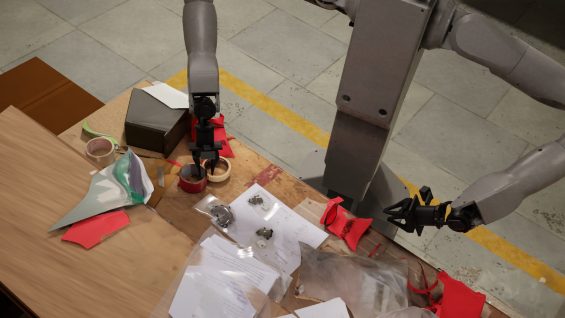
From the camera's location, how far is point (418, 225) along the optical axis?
1669 millimetres

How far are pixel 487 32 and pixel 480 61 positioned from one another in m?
0.08

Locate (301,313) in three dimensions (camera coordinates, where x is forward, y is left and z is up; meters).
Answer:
(1.474, -0.047, -0.382)

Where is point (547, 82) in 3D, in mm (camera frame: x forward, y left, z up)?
(1581, -705, 204)

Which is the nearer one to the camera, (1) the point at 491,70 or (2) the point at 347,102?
(1) the point at 491,70

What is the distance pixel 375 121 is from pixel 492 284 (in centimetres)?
129.1

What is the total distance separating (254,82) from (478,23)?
200.9 cm

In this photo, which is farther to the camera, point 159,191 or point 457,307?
point 159,191

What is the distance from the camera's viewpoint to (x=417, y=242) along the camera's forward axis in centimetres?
283.7

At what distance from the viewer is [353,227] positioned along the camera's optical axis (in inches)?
72.86

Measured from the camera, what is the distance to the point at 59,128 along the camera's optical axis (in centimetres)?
204.9

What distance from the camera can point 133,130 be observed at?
6.366ft

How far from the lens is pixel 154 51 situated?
11.706 feet

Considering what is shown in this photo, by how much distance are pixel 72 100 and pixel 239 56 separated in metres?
1.62

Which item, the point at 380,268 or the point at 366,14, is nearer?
the point at 366,14

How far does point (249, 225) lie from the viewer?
6.003ft

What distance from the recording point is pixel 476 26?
63.08 inches
